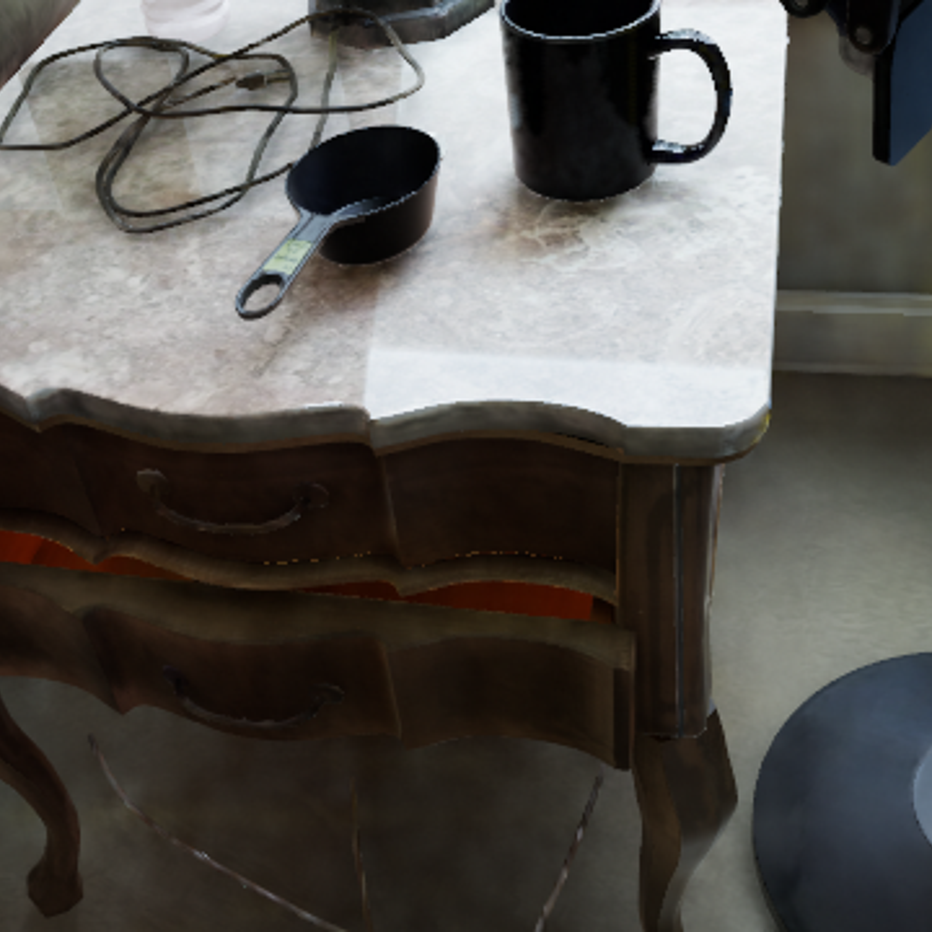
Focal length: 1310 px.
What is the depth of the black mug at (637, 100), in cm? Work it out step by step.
Actual size: about 11.5 cm
Edges: (508, 100), (732, 100)
Apparent size = 732 - 508 = 224 px
Distance = focal length * actual size / apparent size = 1310 * 11.5 / 224 = 67.3 cm
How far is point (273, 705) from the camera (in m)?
0.744
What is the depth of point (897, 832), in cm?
95.2
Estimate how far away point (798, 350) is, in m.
1.407
